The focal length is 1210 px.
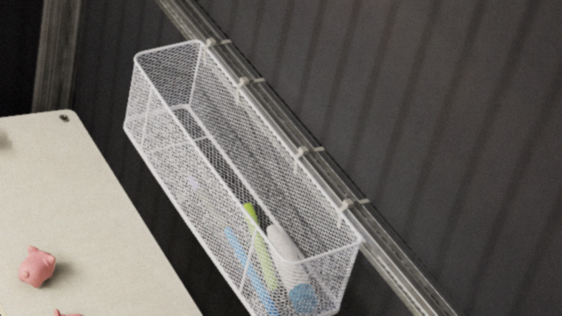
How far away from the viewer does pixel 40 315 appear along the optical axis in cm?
124.4

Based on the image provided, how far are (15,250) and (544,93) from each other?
0.600 metres

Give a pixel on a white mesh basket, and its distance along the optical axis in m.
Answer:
(140,117), 1.542 m

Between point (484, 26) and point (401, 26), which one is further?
point (401, 26)

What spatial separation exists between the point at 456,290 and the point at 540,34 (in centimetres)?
29.6

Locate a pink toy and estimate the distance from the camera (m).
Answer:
(32,271), 1.257 m

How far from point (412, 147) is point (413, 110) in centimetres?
3.9

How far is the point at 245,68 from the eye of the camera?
147.0cm

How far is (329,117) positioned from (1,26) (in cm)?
75.3

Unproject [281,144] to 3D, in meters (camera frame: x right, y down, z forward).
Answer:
(0.001, -0.015, 1.381)

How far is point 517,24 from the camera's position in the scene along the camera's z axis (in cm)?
106.2

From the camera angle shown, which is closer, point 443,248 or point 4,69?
point 443,248

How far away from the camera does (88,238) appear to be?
135.3 centimetres

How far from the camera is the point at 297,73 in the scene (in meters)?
1.396

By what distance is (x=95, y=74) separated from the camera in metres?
1.914

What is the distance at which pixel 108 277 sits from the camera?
4.297ft

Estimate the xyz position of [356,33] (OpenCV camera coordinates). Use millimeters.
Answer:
(79, -131, 1279)

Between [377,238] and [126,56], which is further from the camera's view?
[126,56]

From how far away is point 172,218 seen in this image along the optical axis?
1.778 metres
